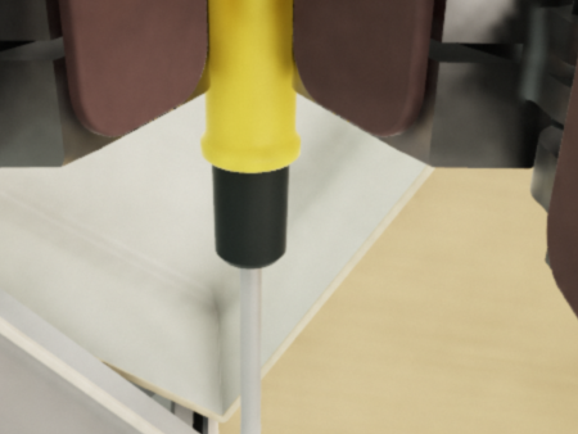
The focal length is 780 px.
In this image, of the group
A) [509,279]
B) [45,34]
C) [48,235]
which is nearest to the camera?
[45,34]

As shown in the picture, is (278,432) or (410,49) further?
(278,432)

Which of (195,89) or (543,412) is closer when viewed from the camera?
(195,89)

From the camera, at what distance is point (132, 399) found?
0.754ft

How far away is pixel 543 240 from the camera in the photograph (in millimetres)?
313

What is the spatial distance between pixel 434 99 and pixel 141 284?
194 mm

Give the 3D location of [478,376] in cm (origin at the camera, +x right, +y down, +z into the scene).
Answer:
(8.3, 7.0, 34.4)

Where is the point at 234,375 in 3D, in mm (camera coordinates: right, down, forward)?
(-18, 52, 256)

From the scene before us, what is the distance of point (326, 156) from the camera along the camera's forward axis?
0.889ft

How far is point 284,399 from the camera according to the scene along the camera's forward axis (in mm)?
341

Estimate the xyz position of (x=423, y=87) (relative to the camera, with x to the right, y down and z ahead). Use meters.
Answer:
(0.018, -0.017, 0.106)

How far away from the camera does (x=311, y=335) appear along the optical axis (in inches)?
12.83

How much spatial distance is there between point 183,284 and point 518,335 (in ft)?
0.480

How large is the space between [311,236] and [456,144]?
151 millimetres

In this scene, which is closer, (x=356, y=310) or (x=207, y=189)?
(x=207, y=189)

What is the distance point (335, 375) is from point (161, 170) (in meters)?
0.126

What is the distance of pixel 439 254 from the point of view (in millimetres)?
312

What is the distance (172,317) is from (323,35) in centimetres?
17.4

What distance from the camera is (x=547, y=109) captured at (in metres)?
0.100

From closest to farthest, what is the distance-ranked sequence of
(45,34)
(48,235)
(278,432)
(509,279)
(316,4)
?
(45,34) < (316,4) < (48,235) < (509,279) < (278,432)

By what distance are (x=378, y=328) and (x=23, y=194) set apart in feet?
0.496

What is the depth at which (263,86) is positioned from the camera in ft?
0.465

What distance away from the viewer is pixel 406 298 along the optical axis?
1.052 feet
